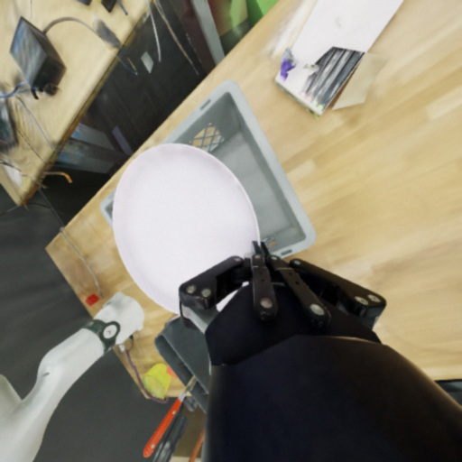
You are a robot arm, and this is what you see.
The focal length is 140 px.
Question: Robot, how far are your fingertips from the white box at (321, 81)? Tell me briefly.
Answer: Approximately 13.7 in.

